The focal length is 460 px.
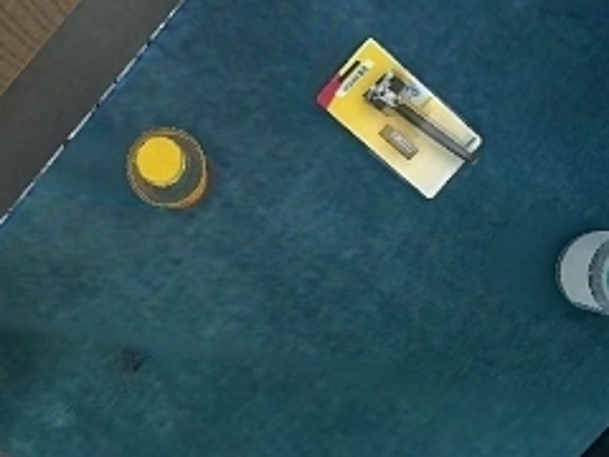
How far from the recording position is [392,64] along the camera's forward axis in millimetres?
545

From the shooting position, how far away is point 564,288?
59.8 centimetres

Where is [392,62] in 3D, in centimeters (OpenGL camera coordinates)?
(8.9, 19.0, -54.5)

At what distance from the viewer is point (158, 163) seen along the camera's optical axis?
30.6 centimetres

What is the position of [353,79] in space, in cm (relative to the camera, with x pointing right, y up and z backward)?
(4.8, 17.0, -53.7)

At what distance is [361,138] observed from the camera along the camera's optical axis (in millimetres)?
545

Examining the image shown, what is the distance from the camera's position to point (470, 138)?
1.885 ft

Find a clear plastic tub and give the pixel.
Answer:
(587,247)

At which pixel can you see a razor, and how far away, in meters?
[407, 133], 0.557 meters

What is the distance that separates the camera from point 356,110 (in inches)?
21.27

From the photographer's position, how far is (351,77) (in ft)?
1.757

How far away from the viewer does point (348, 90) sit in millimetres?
536
